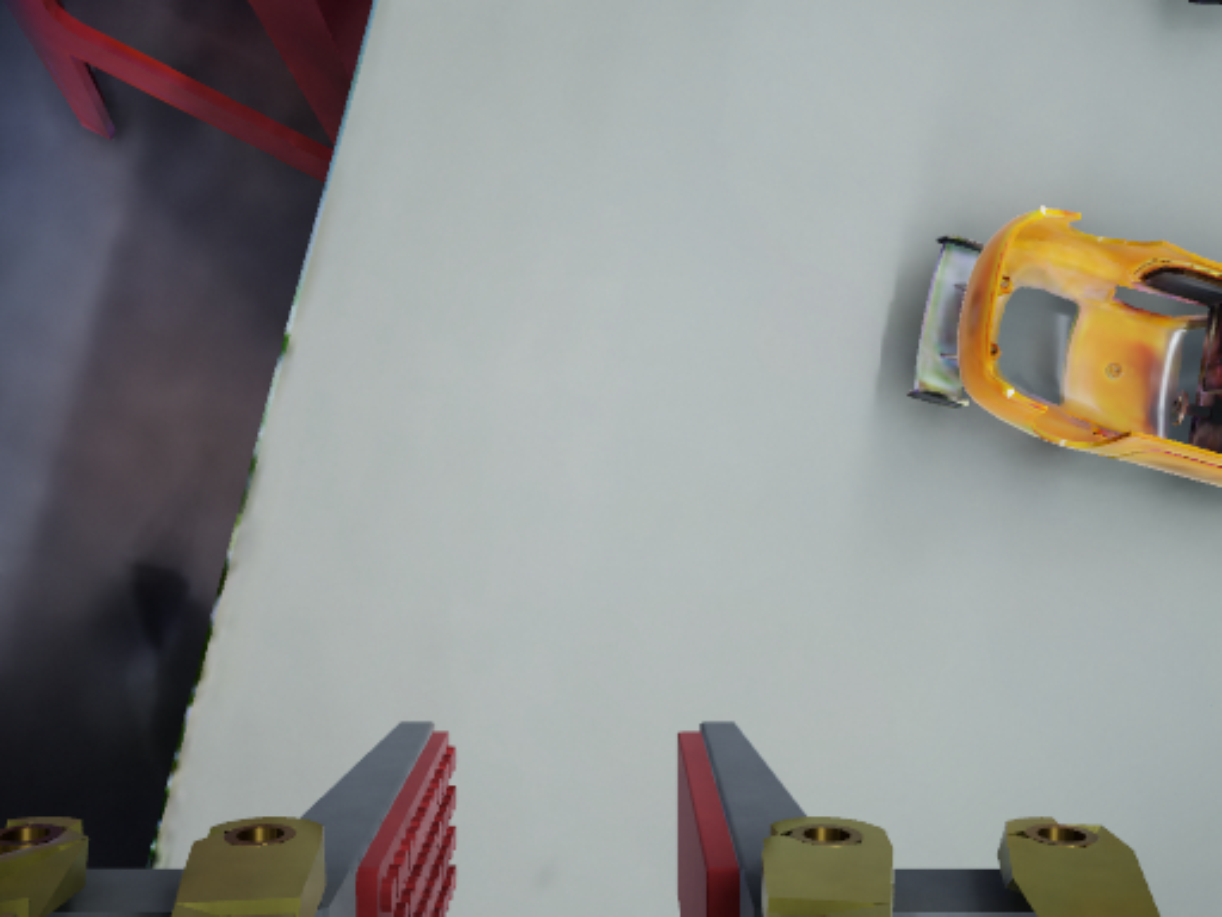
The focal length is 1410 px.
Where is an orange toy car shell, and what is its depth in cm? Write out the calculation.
Pixel: (1051, 314)
Endpoints: (1057, 443), (1110, 239)
Span in pixels = sqrt((1110 - 1057)^2 + (443 - 239)^2) = 211 px
Actual span: about 5.5 cm
Distance = focal length * actual span / span in pixels = 1410 * 5.5 / 211 = 36.8 cm
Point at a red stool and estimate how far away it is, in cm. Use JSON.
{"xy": [56, 44], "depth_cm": 97.0}
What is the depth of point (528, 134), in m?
0.391
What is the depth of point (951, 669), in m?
0.367
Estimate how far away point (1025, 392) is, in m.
0.359
